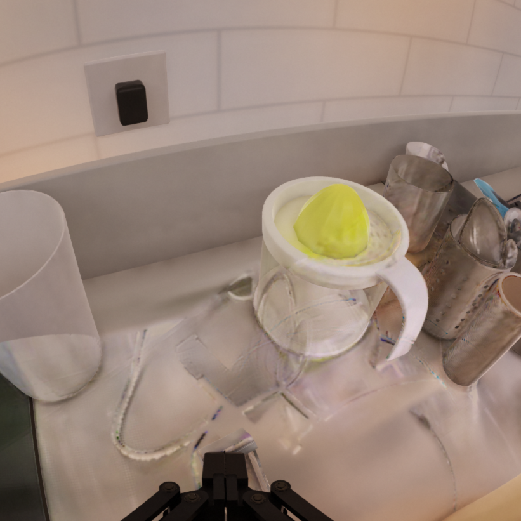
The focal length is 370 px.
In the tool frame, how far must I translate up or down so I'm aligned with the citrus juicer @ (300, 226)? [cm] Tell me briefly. You'd move 8.5 cm up.
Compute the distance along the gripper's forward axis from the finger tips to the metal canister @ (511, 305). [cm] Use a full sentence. The forward distance from the fingertips along the gripper's axis to the metal canister @ (511, 305) is 13.2 cm.
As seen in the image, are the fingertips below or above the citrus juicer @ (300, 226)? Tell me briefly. The fingertips appear below the citrus juicer @ (300, 226) in the image.
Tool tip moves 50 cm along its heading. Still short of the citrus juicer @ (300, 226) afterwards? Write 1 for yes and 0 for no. 0
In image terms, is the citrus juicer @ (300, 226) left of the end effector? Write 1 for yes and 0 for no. 0
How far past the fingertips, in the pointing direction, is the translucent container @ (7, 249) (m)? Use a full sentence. The axial distance from the jaws to the translucent container @ (7, 249) is 0.221 m.
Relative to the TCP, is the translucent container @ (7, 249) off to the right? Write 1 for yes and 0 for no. 0
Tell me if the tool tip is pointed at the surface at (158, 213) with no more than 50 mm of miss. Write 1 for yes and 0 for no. 0
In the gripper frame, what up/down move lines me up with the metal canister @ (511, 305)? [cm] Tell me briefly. It's 1.5 cm up in the gripper's frame.
